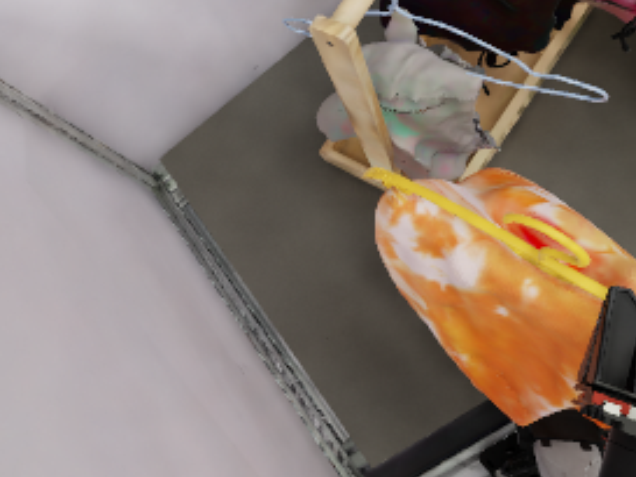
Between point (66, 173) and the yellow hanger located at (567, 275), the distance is 663 millimetres.
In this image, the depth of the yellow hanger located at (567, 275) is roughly 597 millimetres.
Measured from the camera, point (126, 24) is 901 millimetres away.
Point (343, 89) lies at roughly 806 millimetres from the camera.
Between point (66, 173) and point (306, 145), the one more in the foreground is point (66, 173).
